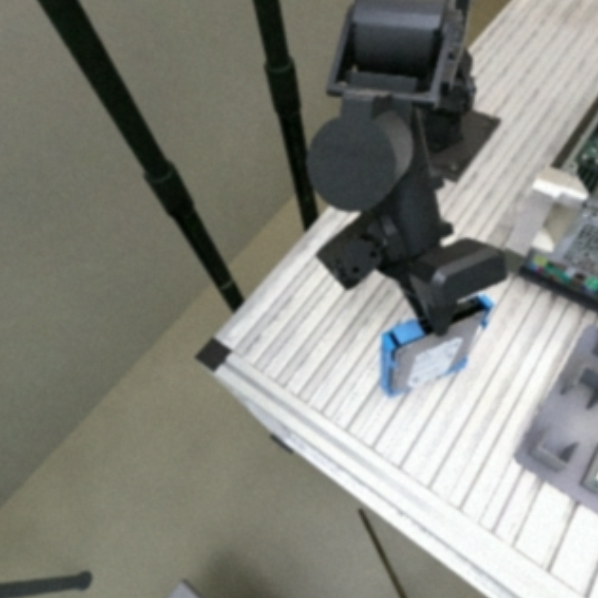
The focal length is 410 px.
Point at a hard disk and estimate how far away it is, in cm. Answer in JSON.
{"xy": [418, 350], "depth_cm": 40.8}
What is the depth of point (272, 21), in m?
0.486
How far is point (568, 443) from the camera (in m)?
0.486
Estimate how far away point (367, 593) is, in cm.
99.0
